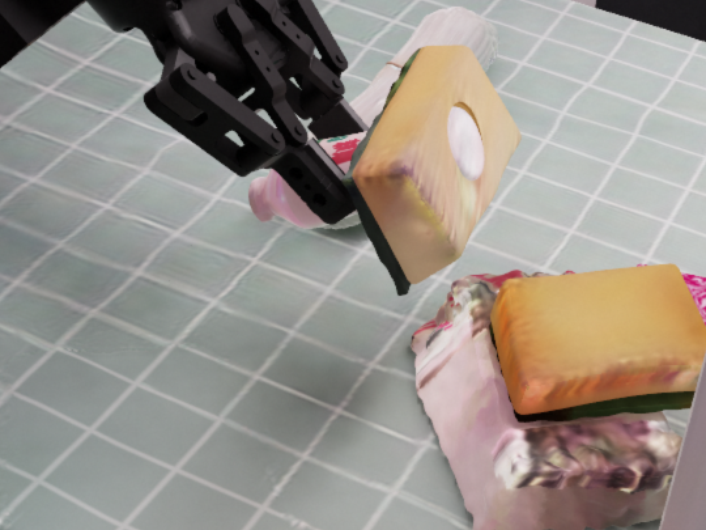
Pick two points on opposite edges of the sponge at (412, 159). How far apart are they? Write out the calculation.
Physical size ≈ 6.8 cm
Endpoints: (366, 133), (490, 203)
Size in pixels = √((490 - 366)² + (203 - 133)²) = 142 px
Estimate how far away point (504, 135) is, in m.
0.73
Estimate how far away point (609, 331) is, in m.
0.73
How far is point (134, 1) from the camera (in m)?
0.66
